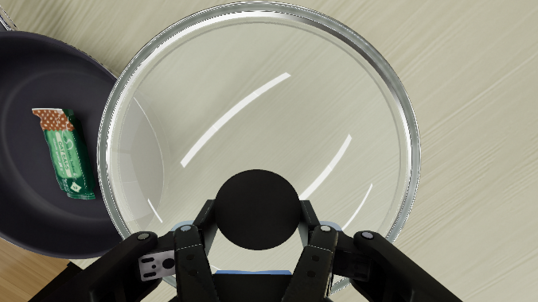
Please estimate the fingertips' distance from the green snack packet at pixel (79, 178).
[a] 50.0 cm [b] 28.9 cm
=> [b]
